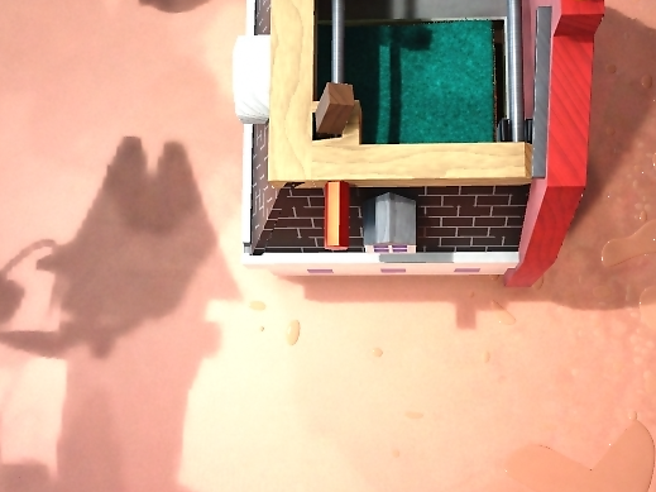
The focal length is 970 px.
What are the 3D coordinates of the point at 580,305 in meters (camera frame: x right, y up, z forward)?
(0.133, -0.031, 0.509)

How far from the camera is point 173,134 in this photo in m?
0.543

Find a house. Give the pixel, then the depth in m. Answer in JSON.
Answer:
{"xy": [560, 52], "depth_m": 0.333}

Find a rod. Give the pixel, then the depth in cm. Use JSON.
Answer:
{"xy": [339, 218], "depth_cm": 37.8}

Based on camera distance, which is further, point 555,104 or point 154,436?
point 154,436

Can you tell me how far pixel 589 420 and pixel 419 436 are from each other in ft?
0.291

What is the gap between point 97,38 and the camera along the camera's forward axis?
556mm

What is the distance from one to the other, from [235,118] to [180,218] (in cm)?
6.4

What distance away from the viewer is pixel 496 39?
1.546 feet

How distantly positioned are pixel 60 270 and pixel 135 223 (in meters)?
0.049

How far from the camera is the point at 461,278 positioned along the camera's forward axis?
51.6cm

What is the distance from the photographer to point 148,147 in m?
0.543

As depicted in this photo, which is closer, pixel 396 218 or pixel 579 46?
pixel 579 46

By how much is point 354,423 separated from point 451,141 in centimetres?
16.3

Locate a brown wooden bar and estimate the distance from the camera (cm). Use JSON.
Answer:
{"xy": [330, 111], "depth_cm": 36.8}

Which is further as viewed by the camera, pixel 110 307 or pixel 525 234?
pixel 110 307

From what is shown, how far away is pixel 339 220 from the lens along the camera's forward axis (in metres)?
0.377

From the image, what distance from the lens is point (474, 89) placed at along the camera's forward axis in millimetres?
441

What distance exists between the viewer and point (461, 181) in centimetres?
38.0

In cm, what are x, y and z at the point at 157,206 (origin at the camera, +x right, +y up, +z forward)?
(-9.4, 2.2, 53.7)
